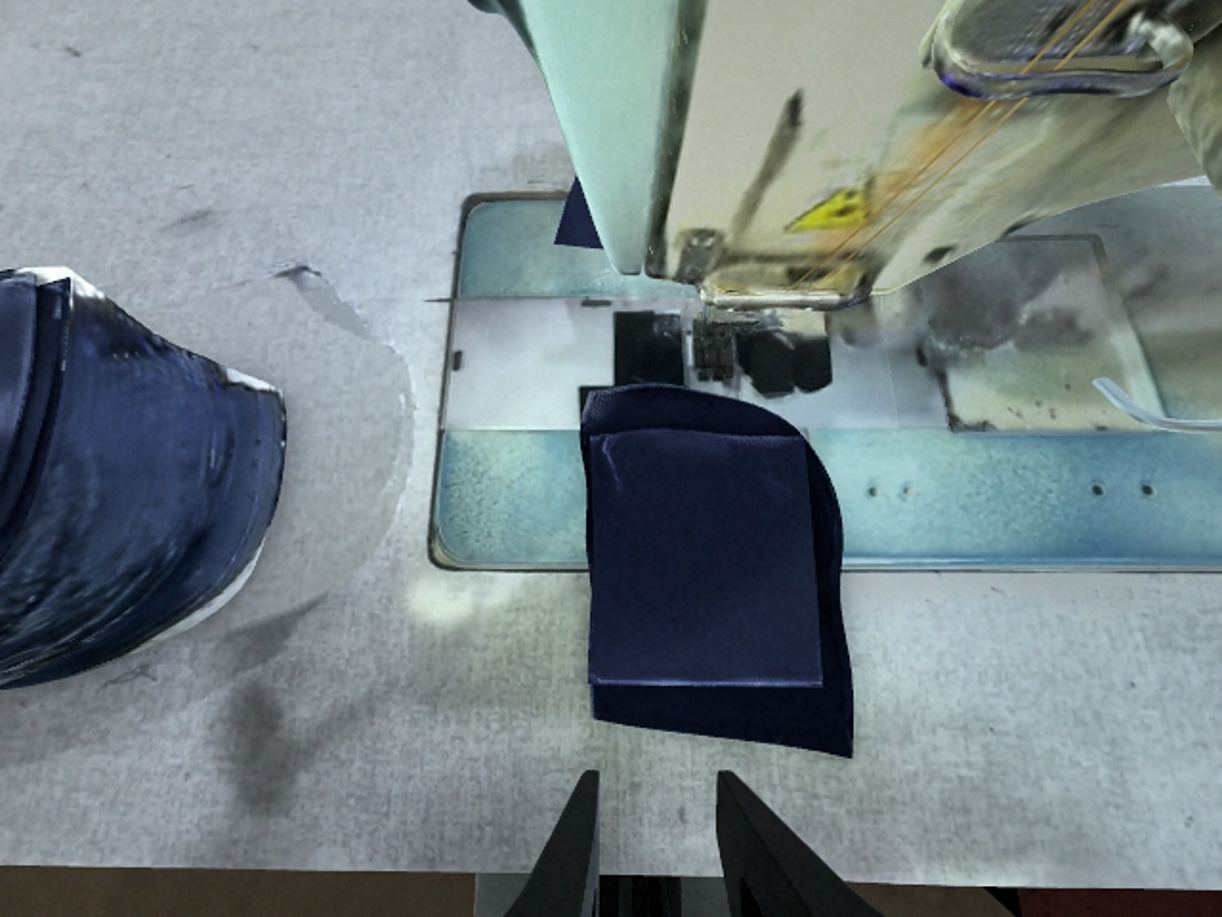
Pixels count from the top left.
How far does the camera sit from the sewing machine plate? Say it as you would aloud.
one hundred eighty-four millimetres

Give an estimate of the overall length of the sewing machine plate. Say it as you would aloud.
one hundred eight millimetres

